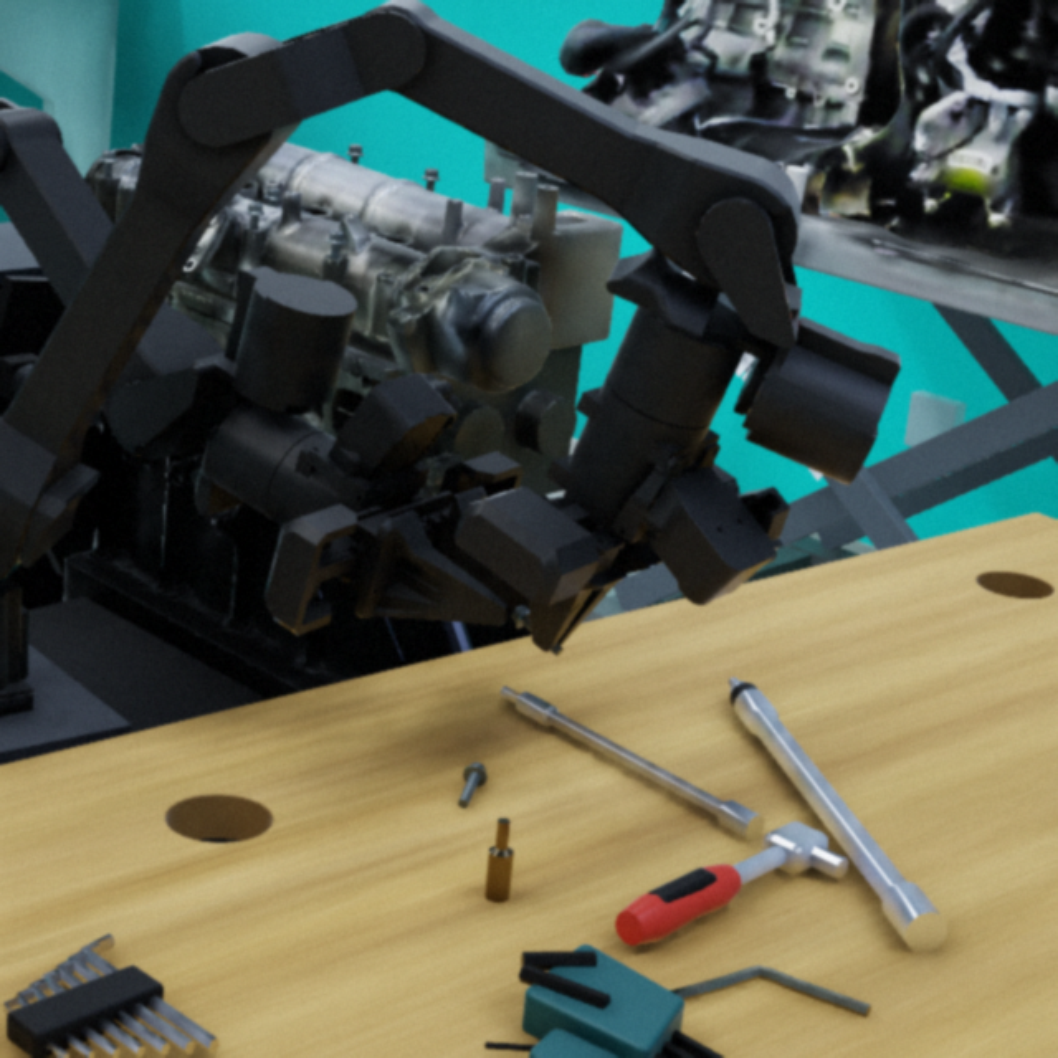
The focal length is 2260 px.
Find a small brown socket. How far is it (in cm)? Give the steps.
Position in the image: (501, 881)
Endpoints: (496, 902), (504, 818)
Size in the image = √((504 - 496)² + (902 - 818)²) = 84 px
True size ≈ 4.2 cm
Distance from the camera = focal length × true size / size in the image = 2260 × 4.2 / 84 = 113.0 cm
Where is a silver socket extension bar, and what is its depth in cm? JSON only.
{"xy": [726, 815], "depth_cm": 115.4}
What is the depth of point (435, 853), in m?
1.107
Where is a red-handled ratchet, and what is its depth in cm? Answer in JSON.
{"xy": [698, 893], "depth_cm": 105.2}
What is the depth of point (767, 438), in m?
1.094
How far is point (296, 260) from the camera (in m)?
1.492
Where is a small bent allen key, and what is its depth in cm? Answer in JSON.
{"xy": [718, 986], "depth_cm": 100.3}
